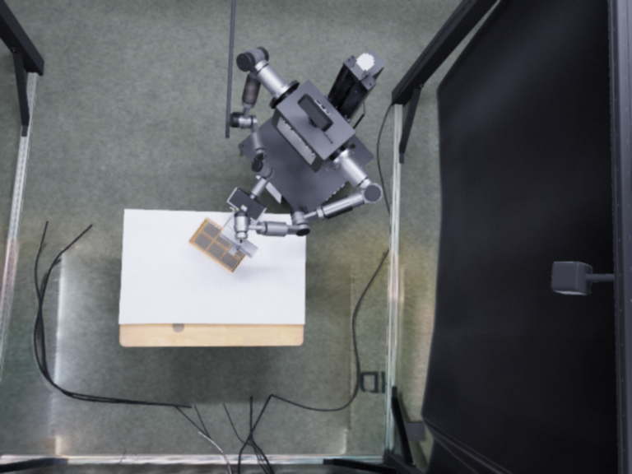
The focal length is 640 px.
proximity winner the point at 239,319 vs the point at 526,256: The point at 526,256
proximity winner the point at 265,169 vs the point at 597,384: The point at 597,384
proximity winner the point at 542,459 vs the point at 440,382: The point at 542,459
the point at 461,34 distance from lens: 278 cm
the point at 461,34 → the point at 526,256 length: 109 cm
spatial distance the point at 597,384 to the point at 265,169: 155 cm
